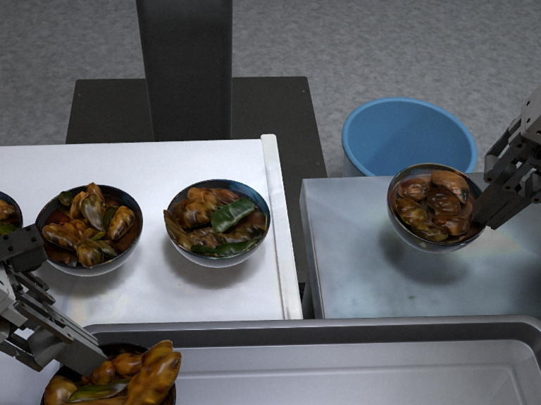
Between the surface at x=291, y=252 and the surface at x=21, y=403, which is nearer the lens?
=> the surface at x=21, y=403
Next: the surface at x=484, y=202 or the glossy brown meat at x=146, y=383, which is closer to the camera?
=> the glossy brown meat at x=146, y=383
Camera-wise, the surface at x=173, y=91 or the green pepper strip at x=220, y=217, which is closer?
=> the green pepper strip at x=220, y=217
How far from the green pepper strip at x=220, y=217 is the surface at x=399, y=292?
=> 8.2 inches
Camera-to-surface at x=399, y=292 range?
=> 25.5 inches
